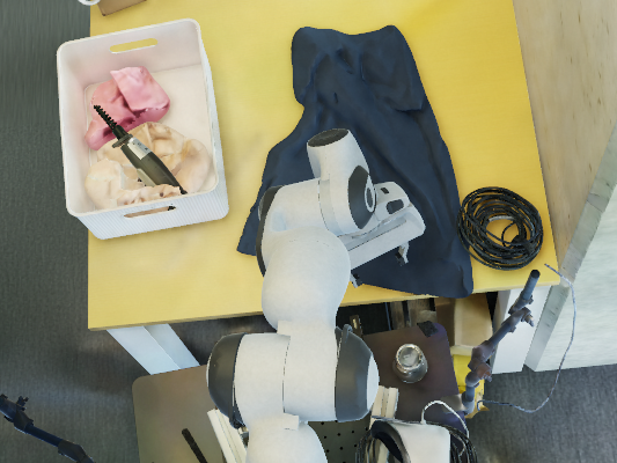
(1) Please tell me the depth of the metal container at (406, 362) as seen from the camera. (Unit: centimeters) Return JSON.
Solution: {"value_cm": 183}
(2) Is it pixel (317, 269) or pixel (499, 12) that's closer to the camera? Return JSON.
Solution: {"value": "pixel (317, 269)"}
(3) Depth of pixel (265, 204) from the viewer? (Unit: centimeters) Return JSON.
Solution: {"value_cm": 161}
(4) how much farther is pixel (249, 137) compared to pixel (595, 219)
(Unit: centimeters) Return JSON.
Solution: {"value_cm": 43}
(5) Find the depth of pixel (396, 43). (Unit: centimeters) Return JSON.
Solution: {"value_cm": 212}
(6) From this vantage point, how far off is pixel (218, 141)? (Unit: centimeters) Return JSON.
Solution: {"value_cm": 204}
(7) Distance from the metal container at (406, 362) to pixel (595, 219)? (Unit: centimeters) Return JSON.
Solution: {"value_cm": 42}
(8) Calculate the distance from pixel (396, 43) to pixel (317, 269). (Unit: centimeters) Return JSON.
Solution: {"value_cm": 93}
